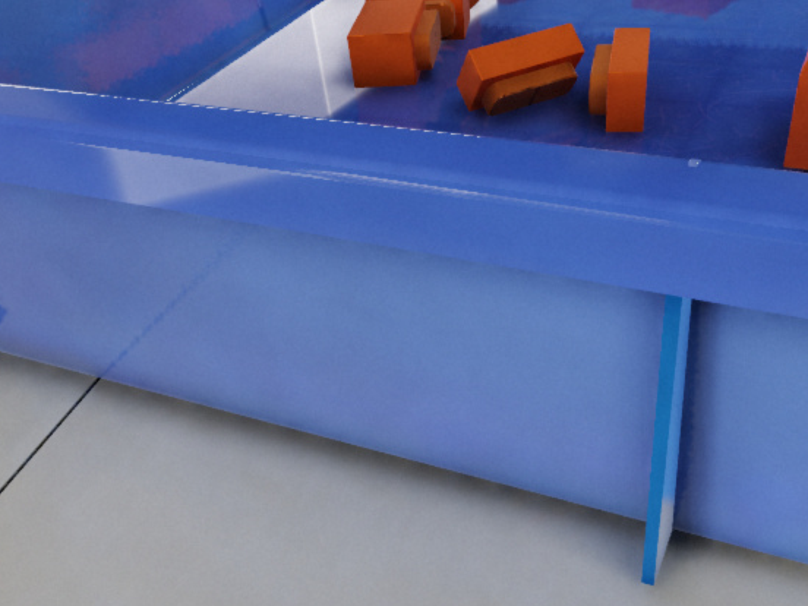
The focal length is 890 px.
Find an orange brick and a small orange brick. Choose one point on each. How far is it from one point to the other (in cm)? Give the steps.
Orange brick: pixel (388, 40), depth ≈ 25.9 cm
Small orange brick: pixel (627, 78), depth ≈ 22.0 cm
Offset in the image plane ≈ 6.6 cm
Depth offset = 25.9 - 22.0 = 3.9 cm
Distance = √(offset in the image plane² + depth offset²) = √(6.6² + 3.9²) = 7.7 cm
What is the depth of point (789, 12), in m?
0.282
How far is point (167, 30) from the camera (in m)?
0.274
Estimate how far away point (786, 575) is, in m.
0.128
